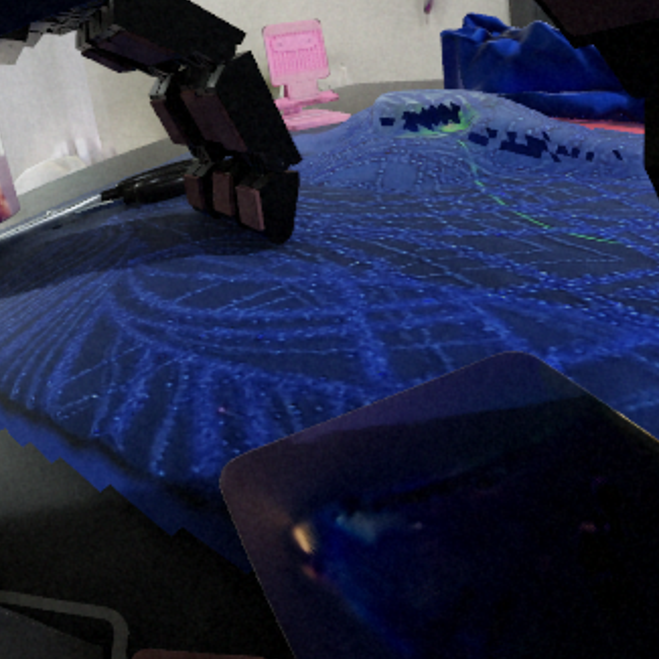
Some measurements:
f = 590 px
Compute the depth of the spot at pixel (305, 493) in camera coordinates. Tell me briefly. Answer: It's about 115mm away.
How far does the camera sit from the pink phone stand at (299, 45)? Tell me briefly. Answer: The pink phone stand at (299, 45) sits about 614mm away.
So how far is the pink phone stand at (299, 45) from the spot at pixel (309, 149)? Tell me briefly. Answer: Roughly 219mm in a straight line.
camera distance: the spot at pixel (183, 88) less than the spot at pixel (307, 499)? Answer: no
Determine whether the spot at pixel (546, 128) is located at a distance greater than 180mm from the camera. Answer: yes
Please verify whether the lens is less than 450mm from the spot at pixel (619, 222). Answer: yes
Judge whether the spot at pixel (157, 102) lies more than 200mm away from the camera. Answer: yes
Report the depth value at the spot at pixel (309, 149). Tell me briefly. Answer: It's 475mm away.
